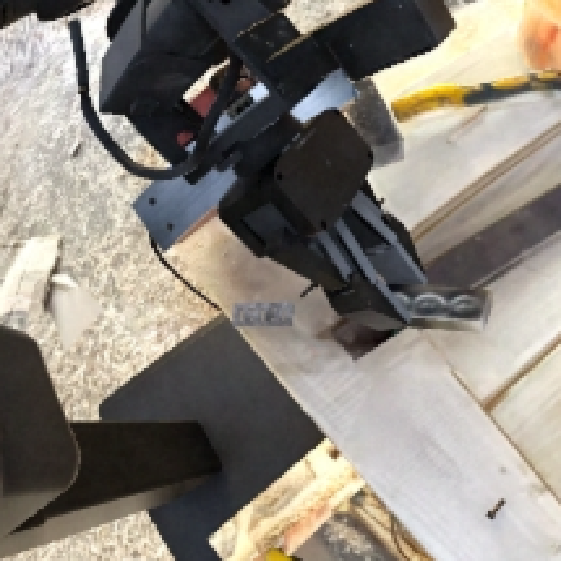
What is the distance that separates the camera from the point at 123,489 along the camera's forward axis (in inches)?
28.04

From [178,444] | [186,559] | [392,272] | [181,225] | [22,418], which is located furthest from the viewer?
[186,559]

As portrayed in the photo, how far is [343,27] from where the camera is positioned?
0.17 meters

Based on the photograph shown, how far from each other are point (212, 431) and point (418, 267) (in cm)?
97.8

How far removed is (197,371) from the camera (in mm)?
1225

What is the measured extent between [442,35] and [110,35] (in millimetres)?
191

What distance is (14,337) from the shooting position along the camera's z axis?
0.42 metres

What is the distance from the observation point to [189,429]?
3.612ft

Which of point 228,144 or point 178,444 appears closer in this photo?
point 228,144

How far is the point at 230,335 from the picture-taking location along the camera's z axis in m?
1.23

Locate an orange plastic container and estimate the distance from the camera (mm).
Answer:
(541, 27), 457 mm

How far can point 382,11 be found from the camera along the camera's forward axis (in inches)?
6.30

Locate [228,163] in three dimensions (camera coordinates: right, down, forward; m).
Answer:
(-0.029, -0.064, 0.256)

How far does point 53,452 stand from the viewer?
37.2 cm

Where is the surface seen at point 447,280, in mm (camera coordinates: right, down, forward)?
(173, -4, 479)

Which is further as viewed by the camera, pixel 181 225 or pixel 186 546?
pixel 186 546

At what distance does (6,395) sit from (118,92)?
0.855ft

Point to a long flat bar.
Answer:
(528,220)

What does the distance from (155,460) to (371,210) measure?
747 millimetres
